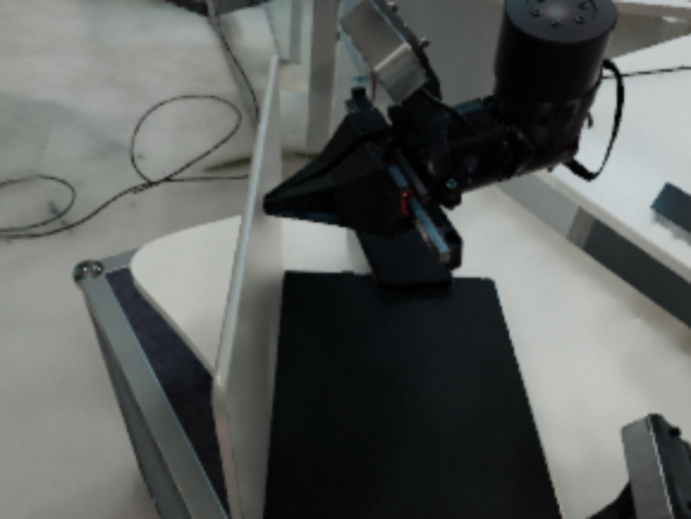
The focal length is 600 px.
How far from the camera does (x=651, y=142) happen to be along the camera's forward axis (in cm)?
75.5

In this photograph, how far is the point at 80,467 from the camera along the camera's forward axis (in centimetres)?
119.3

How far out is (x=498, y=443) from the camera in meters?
0.482

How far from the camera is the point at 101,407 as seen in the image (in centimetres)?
130.1

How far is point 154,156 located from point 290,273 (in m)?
1.596

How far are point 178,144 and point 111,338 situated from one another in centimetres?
150.2

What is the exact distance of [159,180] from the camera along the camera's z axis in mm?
1943

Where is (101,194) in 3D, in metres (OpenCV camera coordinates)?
(-0.747, -0.193, 1.881)

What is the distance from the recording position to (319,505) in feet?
1.424

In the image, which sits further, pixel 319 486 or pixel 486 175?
pixel 319 486

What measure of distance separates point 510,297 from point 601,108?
34.5 cm

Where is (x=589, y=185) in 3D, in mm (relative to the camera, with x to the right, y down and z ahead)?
(285, -85, 698)

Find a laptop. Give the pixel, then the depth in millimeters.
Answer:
(386, 462), 464 millimeters

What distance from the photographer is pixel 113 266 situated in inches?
33.06

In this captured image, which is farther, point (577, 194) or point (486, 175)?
point (577, 194)

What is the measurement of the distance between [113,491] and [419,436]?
0.900 meters

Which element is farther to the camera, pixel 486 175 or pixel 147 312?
pixel 147 312

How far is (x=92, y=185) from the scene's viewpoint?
1.916 m
